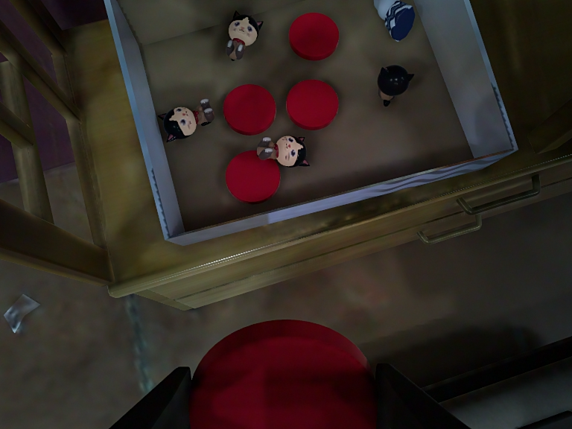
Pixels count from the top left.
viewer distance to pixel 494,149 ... 37 cm
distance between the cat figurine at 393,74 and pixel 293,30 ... 11 cm
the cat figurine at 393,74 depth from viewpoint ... 37 cm
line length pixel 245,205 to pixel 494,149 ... 20 cm
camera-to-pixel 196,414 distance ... 11 cm
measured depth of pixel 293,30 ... 42 cm
